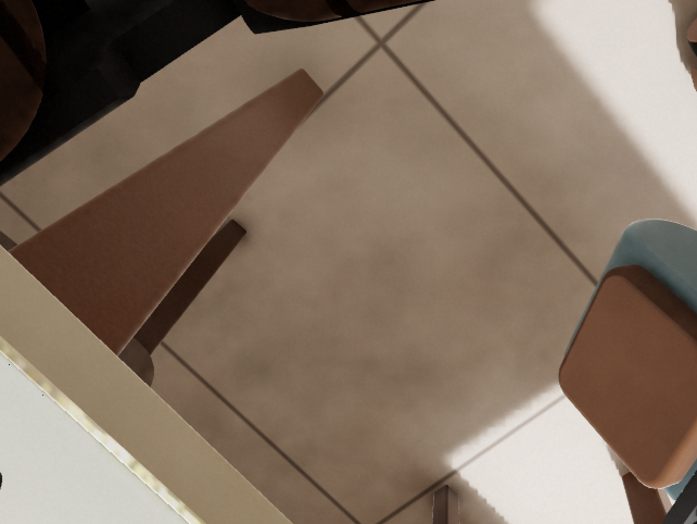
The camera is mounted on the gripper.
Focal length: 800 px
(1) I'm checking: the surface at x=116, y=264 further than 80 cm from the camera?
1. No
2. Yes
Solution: 1
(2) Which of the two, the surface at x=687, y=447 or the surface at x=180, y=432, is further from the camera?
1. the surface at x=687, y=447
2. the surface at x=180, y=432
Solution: 2
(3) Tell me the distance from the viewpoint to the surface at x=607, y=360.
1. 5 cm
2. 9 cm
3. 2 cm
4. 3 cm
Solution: 2
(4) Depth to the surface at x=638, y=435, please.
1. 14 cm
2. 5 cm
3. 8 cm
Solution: 3
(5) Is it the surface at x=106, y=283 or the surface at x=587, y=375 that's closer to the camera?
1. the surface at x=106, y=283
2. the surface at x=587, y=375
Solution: 2
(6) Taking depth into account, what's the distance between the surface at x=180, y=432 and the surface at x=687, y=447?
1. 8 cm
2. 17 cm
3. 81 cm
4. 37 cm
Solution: 2
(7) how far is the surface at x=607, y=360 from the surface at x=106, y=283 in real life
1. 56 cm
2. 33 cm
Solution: 2
